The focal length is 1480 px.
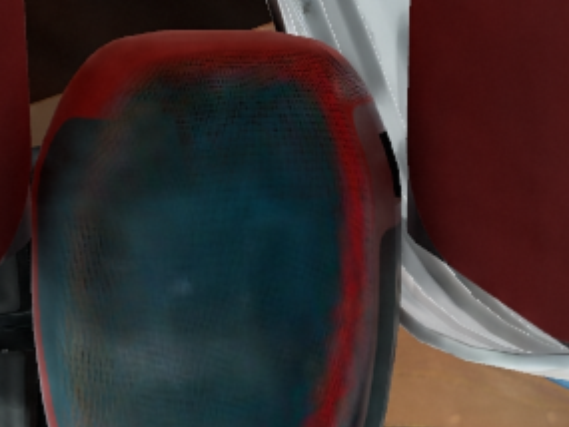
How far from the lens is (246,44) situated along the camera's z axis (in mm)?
121

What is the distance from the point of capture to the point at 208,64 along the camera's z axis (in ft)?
0.390

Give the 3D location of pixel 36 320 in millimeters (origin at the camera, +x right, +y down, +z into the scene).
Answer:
(-21, 9, 127)

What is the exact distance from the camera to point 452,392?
26.2 centimetres

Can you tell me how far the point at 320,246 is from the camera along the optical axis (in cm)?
11.9

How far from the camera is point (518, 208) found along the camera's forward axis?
0.371 ft

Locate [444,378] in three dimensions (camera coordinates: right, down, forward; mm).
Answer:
(28, 29, 262)

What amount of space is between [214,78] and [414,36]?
18 millimetres

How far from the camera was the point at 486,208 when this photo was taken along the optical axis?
0.386ft

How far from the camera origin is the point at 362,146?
12.3cm

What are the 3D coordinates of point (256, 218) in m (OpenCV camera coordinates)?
(-0.002, 0.000, 0.116)

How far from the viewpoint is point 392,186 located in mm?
126

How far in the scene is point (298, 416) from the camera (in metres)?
0.120
